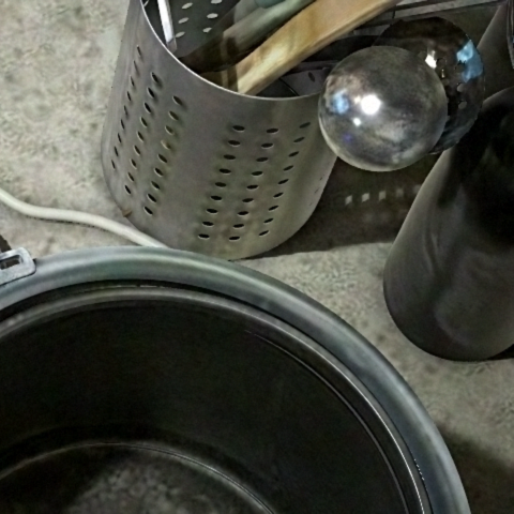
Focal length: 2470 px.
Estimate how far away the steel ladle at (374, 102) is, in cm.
108.1
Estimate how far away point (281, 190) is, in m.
1.195
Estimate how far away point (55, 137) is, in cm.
128.3
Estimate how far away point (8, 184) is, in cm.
126.9
